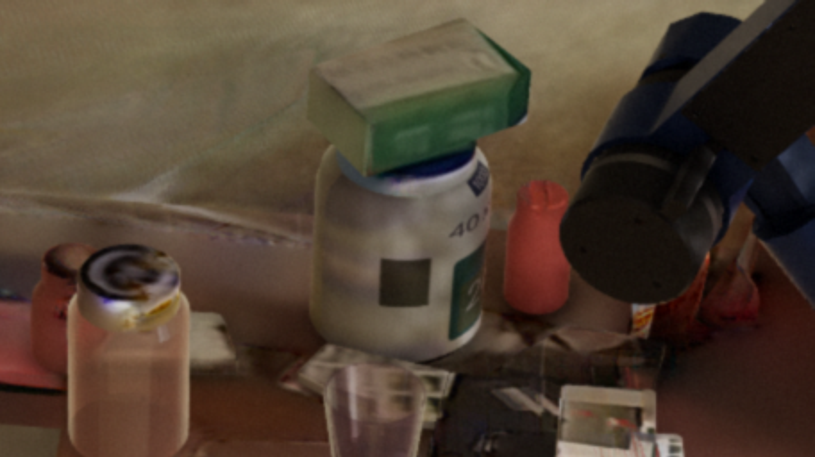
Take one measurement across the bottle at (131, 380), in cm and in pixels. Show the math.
Actual size ≈ 8.5 cm
Edges: (67, 380), (189, 380)
Size in the image = 189 − 67 = 122 px
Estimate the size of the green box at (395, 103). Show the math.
Actual size ≈ 15.2 cm
Edges: (318, 129), (519, 62)
Size in the image = √((519 − 318)² + (129 − 62)²) = 212 px
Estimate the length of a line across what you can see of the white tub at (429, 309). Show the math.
Actual size ≈ 12.5 cm
Edges: (312, 248), (486, 256)
Size in the image = √((486 − 312)² + (256 − 248)²) = 174 px
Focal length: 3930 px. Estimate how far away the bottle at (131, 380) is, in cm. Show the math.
Distance from the camera = focal length × actual size ÷ size in the image = 3930 × 8.5 ÷ 122 = 273.8 cm
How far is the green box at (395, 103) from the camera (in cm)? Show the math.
Distance from the camera = focal length × actual size ÷ size in the image = 3930 × 15.2 ÷ 212 = 281.8 cm
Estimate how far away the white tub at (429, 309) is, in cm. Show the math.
Distance from the camera = focal length × actual size ÷ size in the image = 3930 × 12.5 ÷ 174 = 282.3 cm
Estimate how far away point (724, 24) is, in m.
2.064
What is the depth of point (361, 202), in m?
2.784
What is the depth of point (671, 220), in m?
1.971
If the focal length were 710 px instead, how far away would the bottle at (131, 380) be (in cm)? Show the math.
Distance from the camera = focal length × actual size ÷ size in the image = 710 × 8.5 ÷ 122 = 49.5 cm
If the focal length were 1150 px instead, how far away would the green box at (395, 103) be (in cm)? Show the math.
Distance from the camera = focal length × actual size ÷ size in the image = 1150 × 15.2 ÷ 212 = 82.5 cm
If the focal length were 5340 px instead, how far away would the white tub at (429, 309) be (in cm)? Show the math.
Distance from the camera = focal length × actual size ÷ size in the image = 5340 × 12.5 ÷ 174 = 383.6 cm
